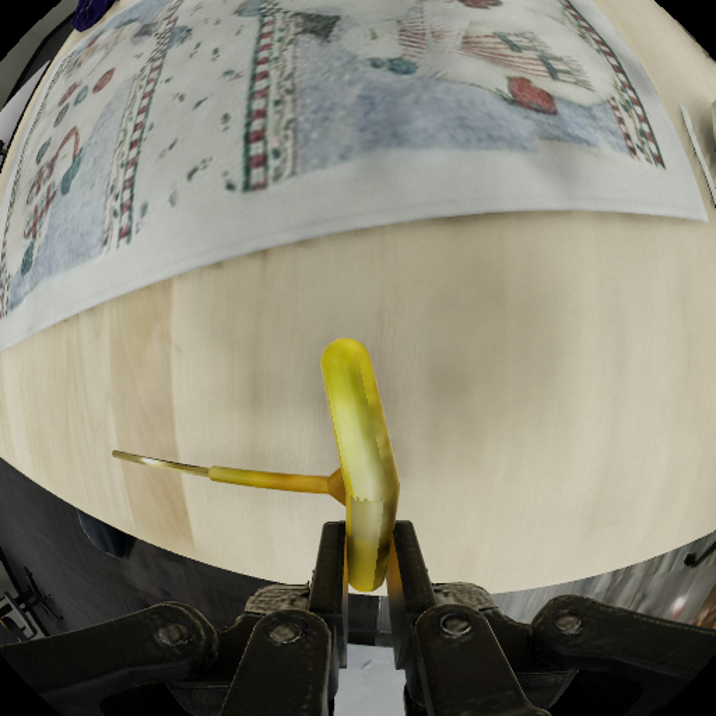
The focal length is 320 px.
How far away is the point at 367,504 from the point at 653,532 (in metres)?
0.159

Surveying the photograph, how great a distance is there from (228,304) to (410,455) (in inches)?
3.38

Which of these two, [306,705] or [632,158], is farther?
[632,158]

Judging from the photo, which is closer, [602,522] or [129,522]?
[602,522]

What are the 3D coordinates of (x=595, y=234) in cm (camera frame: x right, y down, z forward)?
(9.1, -4.8, 9.3)

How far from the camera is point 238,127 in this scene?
0.345 feet

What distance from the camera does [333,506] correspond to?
0.366 feet

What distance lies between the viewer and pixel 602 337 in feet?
0.313

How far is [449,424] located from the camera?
105 mm

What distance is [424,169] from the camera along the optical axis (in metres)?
0.098

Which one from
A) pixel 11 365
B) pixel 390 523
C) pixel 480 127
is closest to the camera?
pixel 390 523

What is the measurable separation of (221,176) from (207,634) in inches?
5.57

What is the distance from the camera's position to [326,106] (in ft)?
0.329

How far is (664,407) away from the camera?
9.2 centimetres

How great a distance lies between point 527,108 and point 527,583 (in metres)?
0.203

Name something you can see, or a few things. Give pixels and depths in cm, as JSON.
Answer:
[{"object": "hex key", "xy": [362, 467], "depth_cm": 6.7}]

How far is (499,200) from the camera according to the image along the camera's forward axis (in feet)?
0.310

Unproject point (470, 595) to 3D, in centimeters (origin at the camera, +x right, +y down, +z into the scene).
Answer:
(2.2, 4.7, 4.8)
